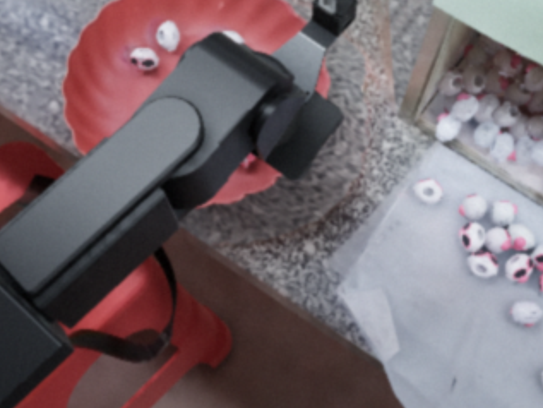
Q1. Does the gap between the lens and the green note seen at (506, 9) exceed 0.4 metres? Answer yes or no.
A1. Yes.

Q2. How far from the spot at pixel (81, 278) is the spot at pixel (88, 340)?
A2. 0.506 metres.

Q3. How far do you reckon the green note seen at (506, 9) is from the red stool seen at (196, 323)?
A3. 0.785 metres.

